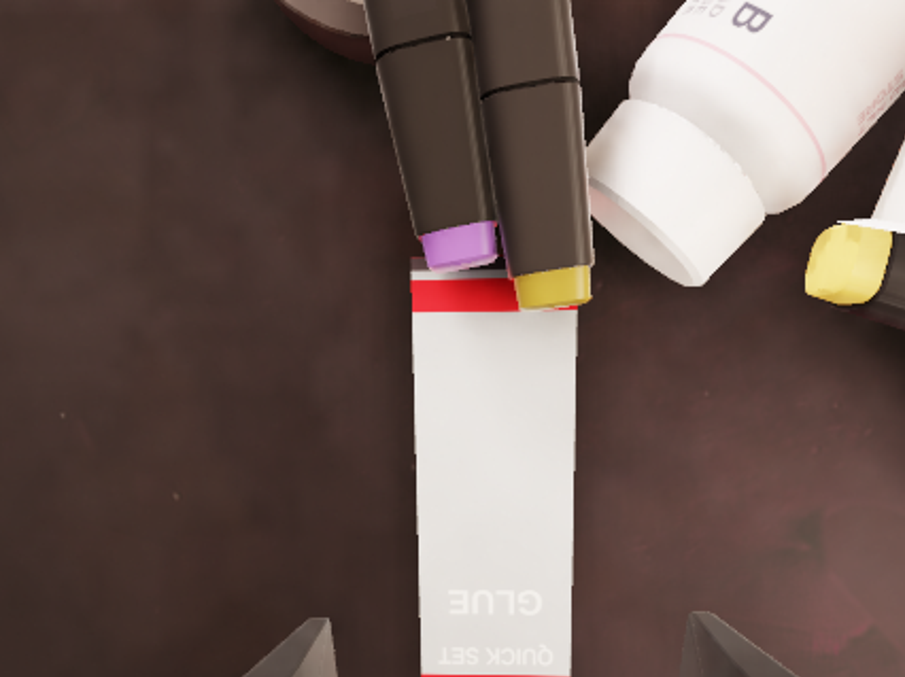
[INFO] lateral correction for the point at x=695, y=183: Right by 25 mm
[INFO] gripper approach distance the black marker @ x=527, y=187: 21 mm
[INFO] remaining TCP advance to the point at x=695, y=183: 26 mm
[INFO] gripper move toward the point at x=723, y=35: Right by 28 mm / up by 83 mm / forward by 31 mm
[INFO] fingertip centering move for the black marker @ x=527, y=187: Right by 1 mm / up by 64 mm
